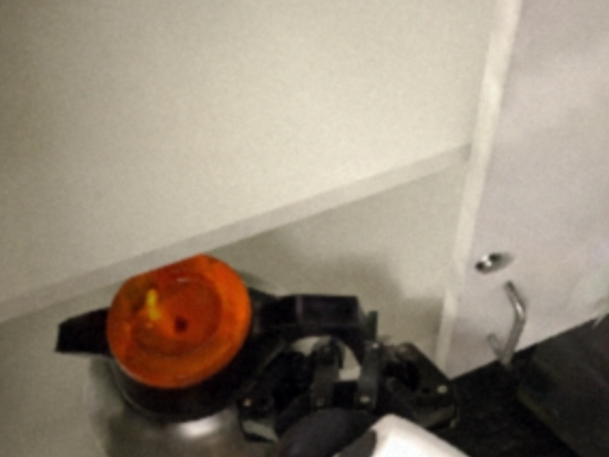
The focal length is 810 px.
pixel column 479, row 314 depth estimate - 62.9cm
extra depth of pixel column 281, row 277 over pixel column 577, row 213 - 19.9cm
range to pixel column 206, row 445 - 53.8cm
pixel column 455, row 194 distance from lens - 76.3cm
spatial distance pixel column 281, row 277 to pixel column 206, row 445 - 22.1cm
